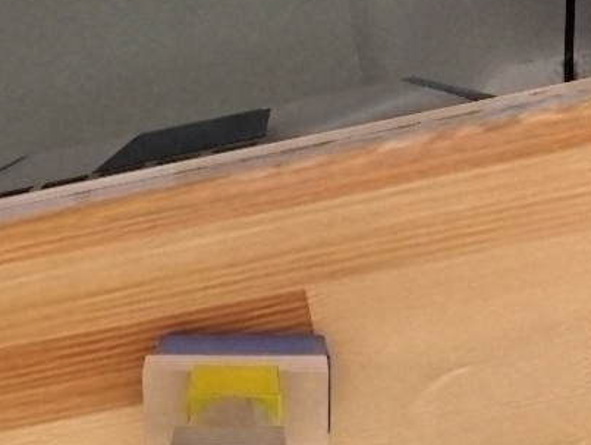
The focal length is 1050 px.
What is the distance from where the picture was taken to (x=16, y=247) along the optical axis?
0.370m

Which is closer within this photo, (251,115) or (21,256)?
(21,256)

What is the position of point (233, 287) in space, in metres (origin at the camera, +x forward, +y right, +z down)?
(0.375, -0.022, 0.023)

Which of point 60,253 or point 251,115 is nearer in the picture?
point 60,253

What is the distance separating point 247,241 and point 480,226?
0.083 metres

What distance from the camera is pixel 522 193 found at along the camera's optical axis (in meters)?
0.373

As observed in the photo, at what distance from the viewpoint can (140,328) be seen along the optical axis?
37.6 cm

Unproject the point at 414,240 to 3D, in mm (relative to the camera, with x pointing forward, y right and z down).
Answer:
(374, 42, 6)

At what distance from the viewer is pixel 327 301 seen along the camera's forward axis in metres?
0.377

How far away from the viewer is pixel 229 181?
1.208ft

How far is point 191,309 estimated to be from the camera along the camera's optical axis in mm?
376

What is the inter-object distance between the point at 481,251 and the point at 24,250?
0.163 m

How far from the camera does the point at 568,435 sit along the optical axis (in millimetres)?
389

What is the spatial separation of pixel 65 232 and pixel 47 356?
0.153 feet

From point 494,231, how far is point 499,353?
1.78 inches

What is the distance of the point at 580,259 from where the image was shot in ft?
1.239

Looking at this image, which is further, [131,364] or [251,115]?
[251,115]
